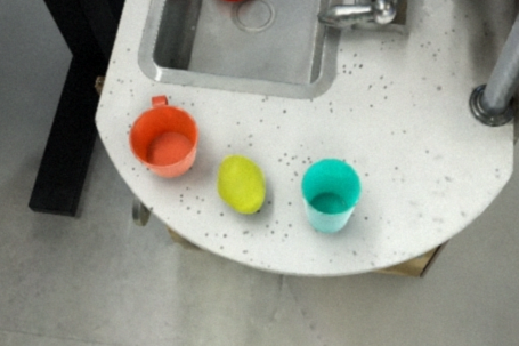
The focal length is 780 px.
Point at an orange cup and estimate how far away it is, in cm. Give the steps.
Pixel: (173, 128)
Opposite edges: (138, 117), (193, 160)
Span in the image = √((193 − 138)² + (160 − 117)²) = 70 px
Physical span ≈ 6.0 cm
Distance from the camera = focal length × physical span ÷ span in the image = 780 × 6.0 ÷ 70 = 66.9 cm
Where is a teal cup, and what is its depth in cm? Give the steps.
Pixel: (330, 182)
Opposite edges: (302, 195), (360, 195)
Span in the image = 360 − 302 = 58 px
Physical span ≈ 5.0 cm
Distance from the camera = focal length × physical span ÷ span in the image = 780 × 5.0 ÷ 58 = 67.2 cm
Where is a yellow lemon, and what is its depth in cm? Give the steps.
Pixel: (242, 170)
Opposite edges: (241, 155), (241, 212)
Span in the image = 212 − 155 = 57 px
Physical span ≈ 4.8 cm
Distance from the camera = focal length × physical span ÷ span in the image = 780 × 4.8 ÷ 57 = 65.7 cm
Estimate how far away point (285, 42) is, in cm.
83.1
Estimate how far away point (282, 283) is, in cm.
122.9
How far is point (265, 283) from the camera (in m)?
1.23
